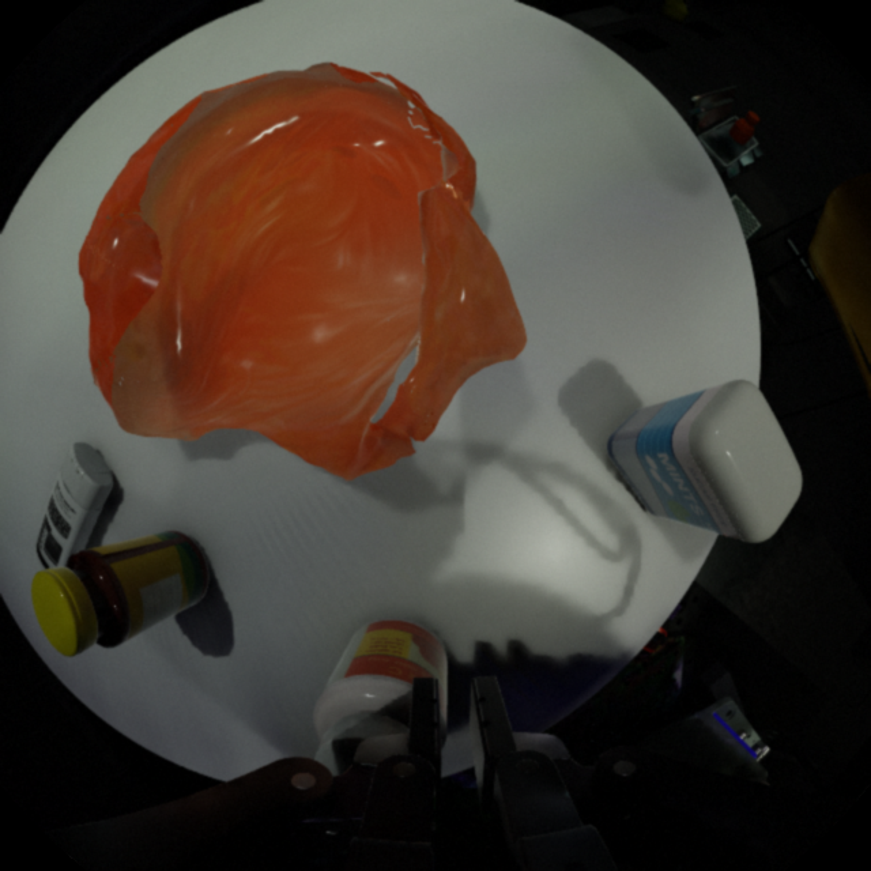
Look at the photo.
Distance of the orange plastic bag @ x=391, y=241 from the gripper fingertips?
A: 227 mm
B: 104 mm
A
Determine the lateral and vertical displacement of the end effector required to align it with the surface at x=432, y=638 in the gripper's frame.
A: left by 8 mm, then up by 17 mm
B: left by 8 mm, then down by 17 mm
B
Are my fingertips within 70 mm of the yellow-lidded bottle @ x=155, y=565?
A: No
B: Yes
A
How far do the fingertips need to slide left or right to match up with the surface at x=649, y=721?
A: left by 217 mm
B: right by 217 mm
B
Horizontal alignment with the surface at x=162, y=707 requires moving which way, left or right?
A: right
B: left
B
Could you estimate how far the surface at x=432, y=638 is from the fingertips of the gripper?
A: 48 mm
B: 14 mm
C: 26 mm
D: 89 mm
D
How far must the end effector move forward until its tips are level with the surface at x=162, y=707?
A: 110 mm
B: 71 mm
A
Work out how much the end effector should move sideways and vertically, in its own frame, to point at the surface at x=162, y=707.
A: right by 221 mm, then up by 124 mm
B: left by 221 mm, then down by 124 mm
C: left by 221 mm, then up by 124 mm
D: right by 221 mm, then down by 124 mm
B
